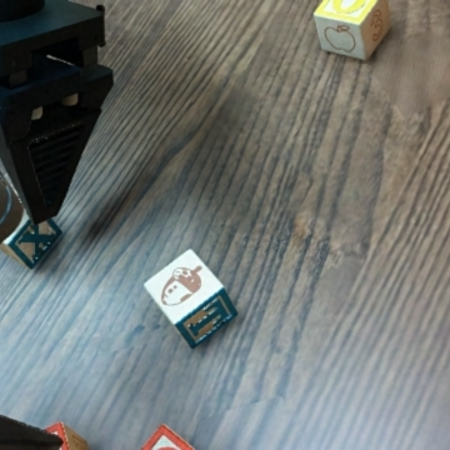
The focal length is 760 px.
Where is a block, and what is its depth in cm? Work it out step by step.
Position in the image: (185, 298)
Endpoints: (167, 266), (217, 331)
Span in the image = sqrt((217 - 167)^2 + (331 - 266)^2) = 82 px
Actual span ≈ 4.1 cm
Distance = focal length * actual span / span in the image = 760 * 4.1 / 82 = 38.0 cm
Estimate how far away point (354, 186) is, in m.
0.399
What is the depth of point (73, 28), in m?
0.331
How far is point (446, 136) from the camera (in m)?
0.395
